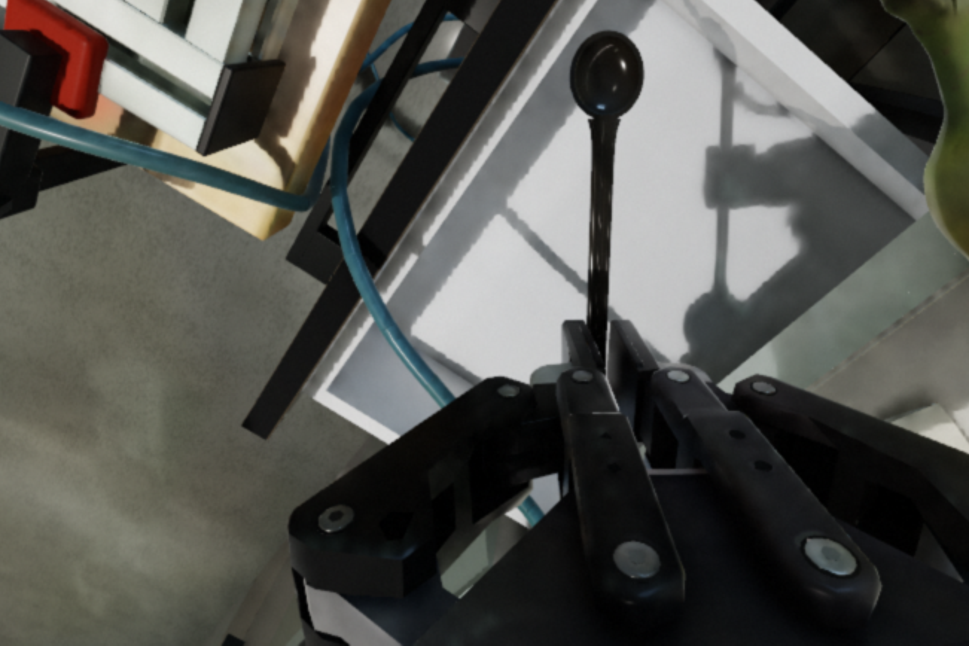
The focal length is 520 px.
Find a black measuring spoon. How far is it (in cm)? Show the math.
Location: (603, 85)
Edge pixels: (607, 31), (607, 343)
Apparent size = 343 - 31 = 312 px
Actual size ≈ 9.3 cm
Depth = focal length · actual size / apparent size = 520 · 9.3 / 312 = 15.5 cm
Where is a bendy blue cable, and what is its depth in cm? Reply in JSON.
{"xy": [340, 210], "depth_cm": 25.6}
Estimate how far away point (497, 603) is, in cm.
7.1
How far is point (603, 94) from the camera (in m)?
0.155
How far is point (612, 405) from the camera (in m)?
0.110
